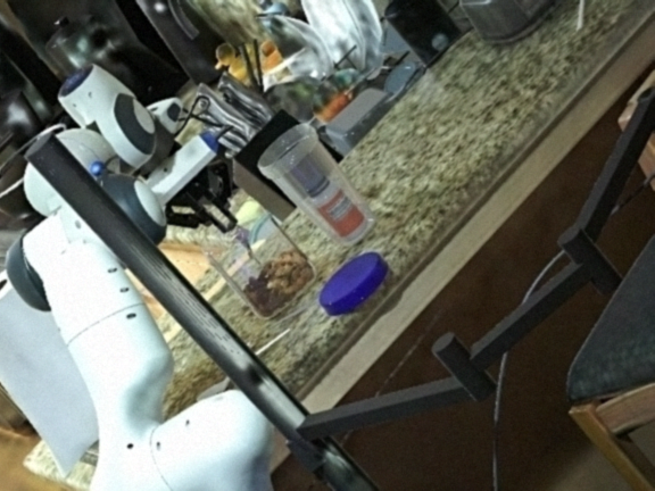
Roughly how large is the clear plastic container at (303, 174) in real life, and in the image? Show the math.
Actual size ≈ 19.9 cm
Edges: (277, 139), (368, 231)
Apparent size = √((368 - 277)² + (231 - 139)²) = 129 px
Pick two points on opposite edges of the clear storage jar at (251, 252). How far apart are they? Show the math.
Actual size ≈ 11.8 cm
Edges: (223, 278), (281, 227)
Apparent size = √((281 - 223)² + (278 - 227)²) = 77 px
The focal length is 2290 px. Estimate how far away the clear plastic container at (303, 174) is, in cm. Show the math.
Depth = focal length × actual size / apparent size = 2290 × 19.9 / 129 = 353.3 cm
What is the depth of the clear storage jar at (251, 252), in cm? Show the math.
Depth = focal length × actual size / apparent size = 2290 × 11.8 / 77 = 350.9 cm
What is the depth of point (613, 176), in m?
2.315
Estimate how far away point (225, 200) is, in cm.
344.9
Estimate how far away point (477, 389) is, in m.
2.275
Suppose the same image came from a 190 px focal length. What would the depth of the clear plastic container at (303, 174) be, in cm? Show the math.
Depth = focal length × actual size / apparent size = 190 × 19.9 / 129 = 29.3 cm
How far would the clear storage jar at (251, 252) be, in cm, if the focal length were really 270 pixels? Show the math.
Depth = focal length × actual size / apparent size = 270 × 11.8 / 77 = 41.4 cm
